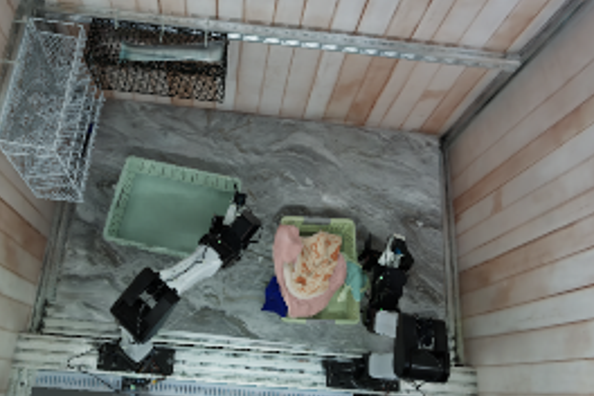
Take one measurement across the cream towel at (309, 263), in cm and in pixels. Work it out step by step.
Physical size ≈ 19.3 cm
Endpoints: (297, 299), (321, 231)
Size in pixels = √((321 - 297)² + (299 - 231)²) = 72 px
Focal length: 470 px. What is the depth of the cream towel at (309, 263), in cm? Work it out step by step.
Depth = focal length × physical size / size in pixels = 470 × 19.3 / 72 = 126.0 cm
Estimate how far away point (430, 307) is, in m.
1.34
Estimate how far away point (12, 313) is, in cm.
120.9
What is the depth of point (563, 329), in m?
1.00
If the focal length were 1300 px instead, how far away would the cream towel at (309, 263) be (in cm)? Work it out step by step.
Depth = focal length × physical size / size in pixels = 1300 × 19.3 / 72 = 348.5 cm
